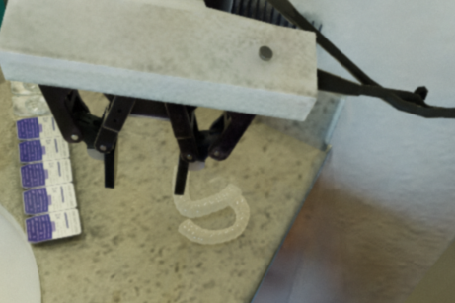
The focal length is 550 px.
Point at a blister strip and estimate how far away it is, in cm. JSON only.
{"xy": [44, 137], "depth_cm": 54.0}
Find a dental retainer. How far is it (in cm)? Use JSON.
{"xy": [216, 204], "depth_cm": 52.5}
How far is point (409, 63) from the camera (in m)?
0.519
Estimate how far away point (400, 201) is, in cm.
64.0
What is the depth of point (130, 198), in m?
0.526
